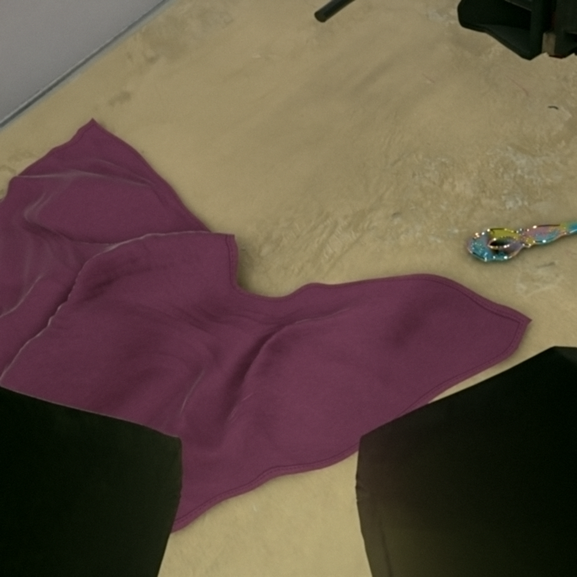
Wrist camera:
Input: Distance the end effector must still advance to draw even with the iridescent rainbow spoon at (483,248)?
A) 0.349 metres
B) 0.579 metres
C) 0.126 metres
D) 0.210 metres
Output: D) 0.210 metres
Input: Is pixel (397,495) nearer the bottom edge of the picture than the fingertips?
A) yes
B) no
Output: A) yes
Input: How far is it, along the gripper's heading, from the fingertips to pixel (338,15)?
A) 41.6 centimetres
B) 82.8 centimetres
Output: A) 41.6 centimetres
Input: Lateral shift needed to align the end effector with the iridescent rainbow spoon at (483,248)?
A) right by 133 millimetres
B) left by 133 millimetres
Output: A) right by 133 millimetres
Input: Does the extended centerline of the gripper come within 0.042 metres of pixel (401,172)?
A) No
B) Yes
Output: A) No
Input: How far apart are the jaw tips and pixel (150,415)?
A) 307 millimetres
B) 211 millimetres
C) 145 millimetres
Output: B) 211 millimetres
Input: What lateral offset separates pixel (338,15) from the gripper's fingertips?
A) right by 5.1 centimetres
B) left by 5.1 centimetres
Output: A) right by 5.1 centimetres
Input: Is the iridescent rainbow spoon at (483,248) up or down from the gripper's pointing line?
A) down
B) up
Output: A) down
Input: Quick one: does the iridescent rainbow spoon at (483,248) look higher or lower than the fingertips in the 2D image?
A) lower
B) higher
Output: B) higher
